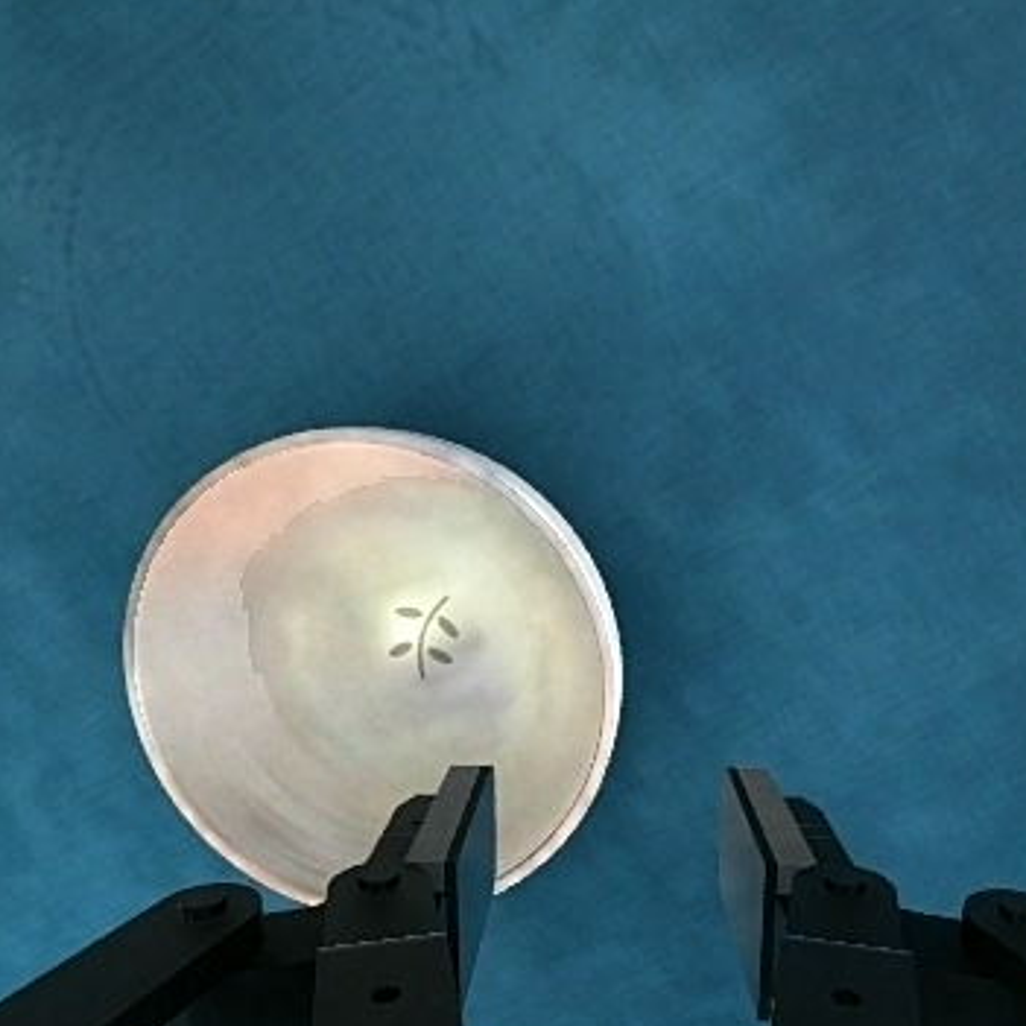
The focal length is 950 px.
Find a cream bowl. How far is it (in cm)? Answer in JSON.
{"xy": [296, 603], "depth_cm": 26.0}
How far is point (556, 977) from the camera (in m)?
0.29
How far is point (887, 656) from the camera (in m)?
0.26
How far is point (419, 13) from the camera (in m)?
0.23
